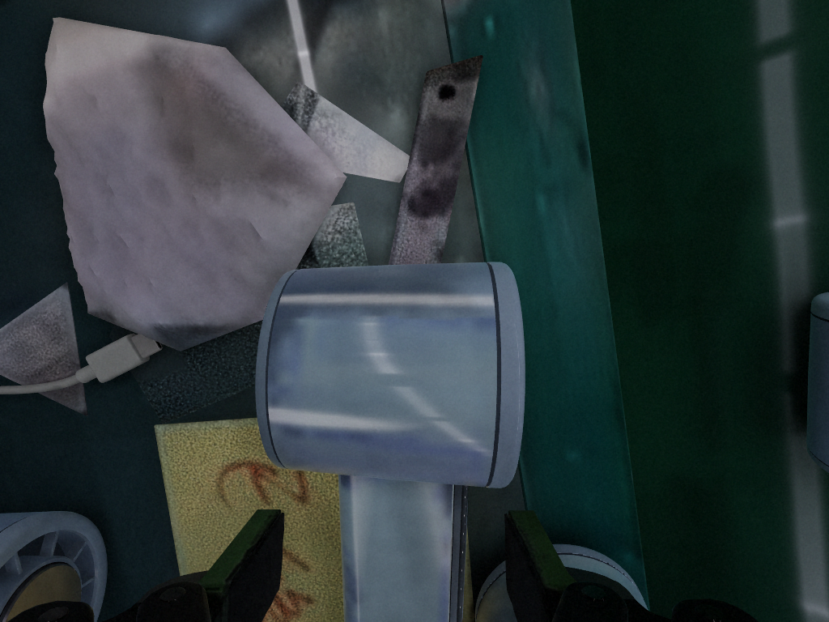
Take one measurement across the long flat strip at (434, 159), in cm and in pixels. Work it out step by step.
Actual span ~ 1.7 cm
Edges: (409, 154), (461, 165)
Span in the image = sqrt((461 - 409)**2 + (165 - 154)**2) = 53 px
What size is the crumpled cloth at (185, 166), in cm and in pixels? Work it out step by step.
Actual span ~ 9.3 cm
Edges: (153, 340), (209, 44)
Span in the image = sqrt((209 - 153)**2 + (340 - 44)**2) = 301 px
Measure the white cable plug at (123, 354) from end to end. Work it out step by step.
Actual span ~ 2.9 cm
Edges: (76, 379), (152, 340)
Span in the image = sqrt((152 - 76)**2 + (379 - 340)**2) = 85 px
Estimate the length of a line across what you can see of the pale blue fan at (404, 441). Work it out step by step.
Actual span ~ 5.8 cm
Edges: (262, 441), (521, 441)
Span in the image = 521 - 262 = 259 px
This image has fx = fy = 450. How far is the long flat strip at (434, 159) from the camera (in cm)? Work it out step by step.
Depth = focal length * actual span / span in the image = 450 * 1.7 / 53 = 14.4 cm
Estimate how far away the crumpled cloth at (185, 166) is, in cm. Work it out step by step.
Depth = focal length * actual span / span in the image = 450 * 9.3 / 301 = 13.9 cm
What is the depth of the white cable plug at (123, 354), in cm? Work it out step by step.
Depth = focal length * actual span / span in the image = 450 * 2.9 / 85 = 15.4 cm
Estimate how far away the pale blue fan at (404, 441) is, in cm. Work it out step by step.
Depth = focal length * actual span / span in the image = 450 * 5.8 / 259 = 10.1 cm
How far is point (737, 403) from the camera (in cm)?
17.9
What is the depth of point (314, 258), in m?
0.151
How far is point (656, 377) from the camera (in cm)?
17.7
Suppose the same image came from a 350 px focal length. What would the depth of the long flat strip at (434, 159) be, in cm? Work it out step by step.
Depth = focal length * actual span / span in the image = 350 * 1.7 / 53 = 11.2 cm
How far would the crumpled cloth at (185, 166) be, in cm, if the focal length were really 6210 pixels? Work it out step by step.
Depth = focal length * actual span / span in the image = 6210 * 9.3 / 301 = 191.9 cm
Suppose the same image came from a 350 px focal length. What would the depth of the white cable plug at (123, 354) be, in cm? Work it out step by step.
Depth = focal length * actual span / span in the image = 350 * 2.9 / 85 = 11.9 cm
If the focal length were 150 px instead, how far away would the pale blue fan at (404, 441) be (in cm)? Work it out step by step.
Depth = focal length * actual span / span in the image = 150 * 5.8 / 259 = 3.4 cm
